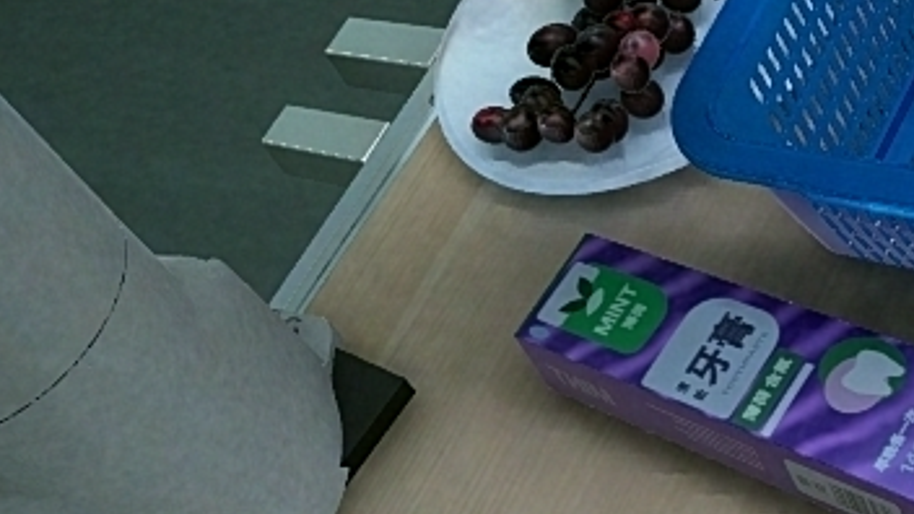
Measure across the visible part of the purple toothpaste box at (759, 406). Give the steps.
Physical span ≈ 6.5 cm
Endpoints: (733, 466), (803, 306)
Apparent span = √((803 - 733)² + (466 - 306)²) = 175 px
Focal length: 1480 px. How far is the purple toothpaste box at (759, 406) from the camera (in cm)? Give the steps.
Distance from the camera = focal length × physical span / apparent span = 1480 × 6.5 / 175 = 55.0 cm
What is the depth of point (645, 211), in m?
0.66
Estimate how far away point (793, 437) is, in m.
0.52
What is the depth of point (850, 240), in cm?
56.6
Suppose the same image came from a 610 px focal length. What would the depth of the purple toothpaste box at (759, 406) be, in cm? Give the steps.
Distance from the camera = focal length × physical span / apparent span = 610 × 6.5 / 175 = 22.7 cm
